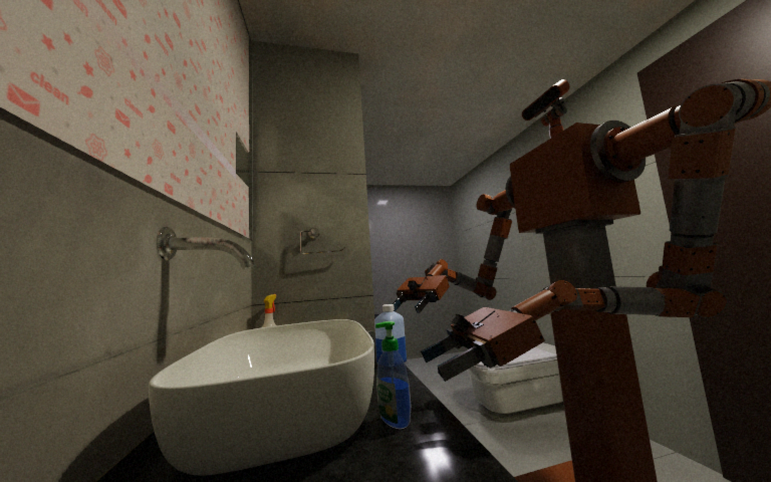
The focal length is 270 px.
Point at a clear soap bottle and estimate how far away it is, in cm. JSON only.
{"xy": [396, 384], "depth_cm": 44.0}
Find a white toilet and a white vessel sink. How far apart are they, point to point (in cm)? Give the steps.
White toilet: at (529, 391), depth ≈ 182.0 cm
White vessel sink: at (247, 386), depth ≈ 34.2 cm
Offset in the image plane ≈ 142.4 cm
Depth offset = 182.0 − 34.2 = 147.8 cm
Distance = √(offset in the image plane² + depth offset²) = √(142.4² + 147.8²) = 205.2 cm
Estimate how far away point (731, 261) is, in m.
1.177
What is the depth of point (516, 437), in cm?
162.5
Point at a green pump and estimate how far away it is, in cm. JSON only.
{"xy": [387, 343], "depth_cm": 46.4}
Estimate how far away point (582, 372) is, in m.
0.748
